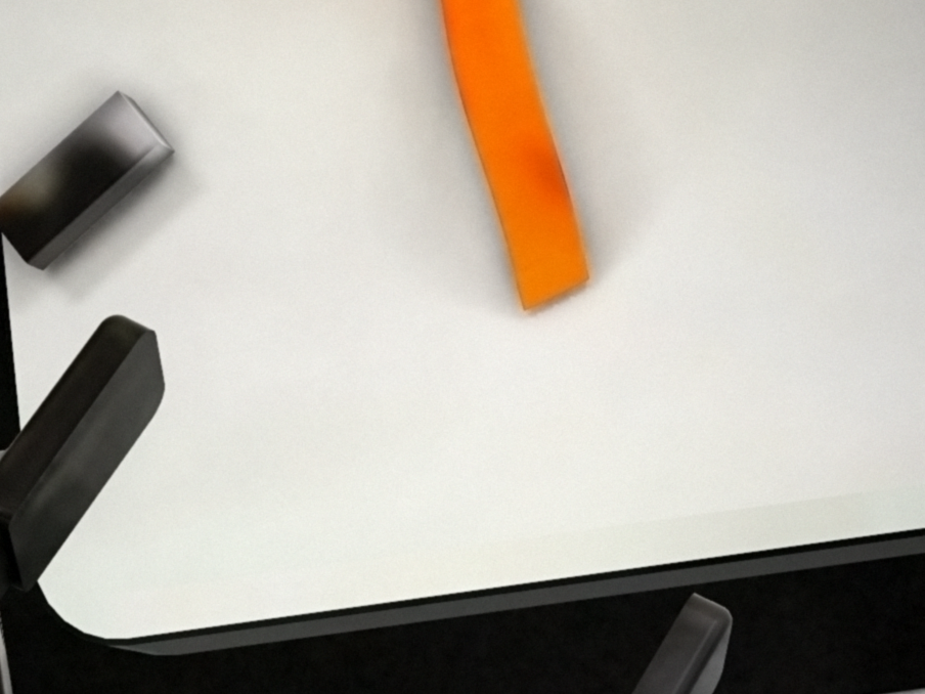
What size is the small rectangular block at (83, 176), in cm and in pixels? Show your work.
Physical span: about 3.3 cm
Edge pixels: (10, 243), (149, 118)
Apparent span = sqrt((149 - 10)^2 + (243 - 118)^2) = 187 px
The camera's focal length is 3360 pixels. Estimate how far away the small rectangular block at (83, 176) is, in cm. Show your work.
Distance = focal length * physical span / apparent span = 3360 * 3.3 / 187 = 59.3 cm
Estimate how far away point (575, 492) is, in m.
0.57
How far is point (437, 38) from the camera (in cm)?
58.5
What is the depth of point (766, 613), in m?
1.31
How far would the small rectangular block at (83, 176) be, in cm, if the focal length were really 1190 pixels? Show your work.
Distance = focal length * physical span / apparent span = 1190 * 3.3 / 187 = 21.0 cm
